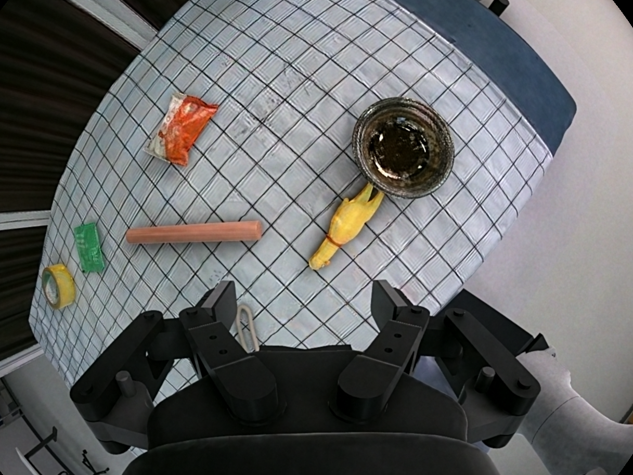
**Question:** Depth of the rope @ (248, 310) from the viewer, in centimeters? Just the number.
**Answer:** 37.6

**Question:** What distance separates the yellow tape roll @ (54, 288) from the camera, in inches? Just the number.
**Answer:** 16.4

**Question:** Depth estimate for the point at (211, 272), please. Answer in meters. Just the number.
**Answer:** 0.382

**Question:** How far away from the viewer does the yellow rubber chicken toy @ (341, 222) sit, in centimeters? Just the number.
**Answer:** 32.7

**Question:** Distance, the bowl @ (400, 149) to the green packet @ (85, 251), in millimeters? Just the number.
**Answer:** 593

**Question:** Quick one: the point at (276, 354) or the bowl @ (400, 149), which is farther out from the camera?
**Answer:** bowl @ (400, 149)

